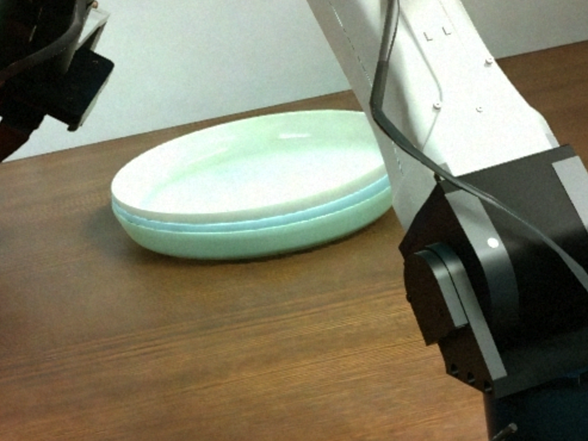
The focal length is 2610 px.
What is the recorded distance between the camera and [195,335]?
1452mm

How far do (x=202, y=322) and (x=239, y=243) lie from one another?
0.281 ft

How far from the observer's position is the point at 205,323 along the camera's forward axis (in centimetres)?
146.7

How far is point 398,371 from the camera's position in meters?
1.363

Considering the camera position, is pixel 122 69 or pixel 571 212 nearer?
pixel 571 212

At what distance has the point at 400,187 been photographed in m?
1.124

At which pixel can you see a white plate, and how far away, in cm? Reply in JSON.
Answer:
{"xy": [313, 162], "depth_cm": 165.5}

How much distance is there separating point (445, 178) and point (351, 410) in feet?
0.893

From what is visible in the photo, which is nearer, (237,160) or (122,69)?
(237,160)

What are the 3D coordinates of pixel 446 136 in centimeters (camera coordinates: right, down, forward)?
(6.4, -3.5, 110.4)

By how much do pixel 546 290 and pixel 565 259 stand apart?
0.62 inches

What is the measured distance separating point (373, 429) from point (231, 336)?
169 millimetres

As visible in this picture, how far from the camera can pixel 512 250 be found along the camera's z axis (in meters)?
1.081

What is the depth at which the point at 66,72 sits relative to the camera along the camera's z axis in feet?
5.047

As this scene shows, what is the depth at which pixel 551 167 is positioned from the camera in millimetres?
1107

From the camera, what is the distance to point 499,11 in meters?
1.890

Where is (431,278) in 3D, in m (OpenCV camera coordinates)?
(0.057, 0.024, 1.085)

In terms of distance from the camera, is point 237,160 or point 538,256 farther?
point 237,160
